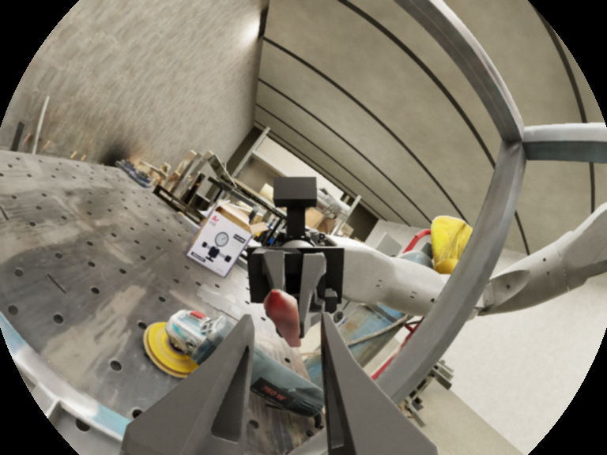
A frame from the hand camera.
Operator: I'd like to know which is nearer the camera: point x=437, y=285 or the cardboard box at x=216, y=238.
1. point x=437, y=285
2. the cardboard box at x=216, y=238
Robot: 1
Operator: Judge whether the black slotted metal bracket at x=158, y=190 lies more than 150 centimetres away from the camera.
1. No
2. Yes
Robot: 1
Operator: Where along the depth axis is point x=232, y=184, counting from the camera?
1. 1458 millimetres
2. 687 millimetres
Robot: 1
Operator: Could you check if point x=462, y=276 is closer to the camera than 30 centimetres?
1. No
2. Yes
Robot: 2
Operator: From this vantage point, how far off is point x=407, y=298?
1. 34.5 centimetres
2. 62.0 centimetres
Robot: 1
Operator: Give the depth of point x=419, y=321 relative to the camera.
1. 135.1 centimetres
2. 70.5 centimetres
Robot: 2
